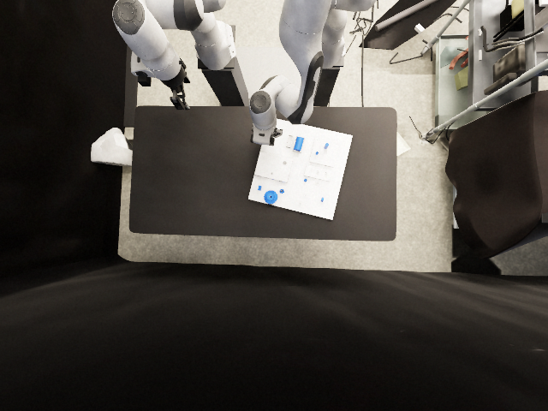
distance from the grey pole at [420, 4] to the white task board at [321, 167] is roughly 1780 millimeters
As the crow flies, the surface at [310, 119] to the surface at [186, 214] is 708 millimeters.
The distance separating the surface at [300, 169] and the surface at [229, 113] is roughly 416 millimeters.
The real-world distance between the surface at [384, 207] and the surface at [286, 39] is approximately 779 millimeters.
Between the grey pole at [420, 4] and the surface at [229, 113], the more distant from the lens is the grey pole at [420, 4].
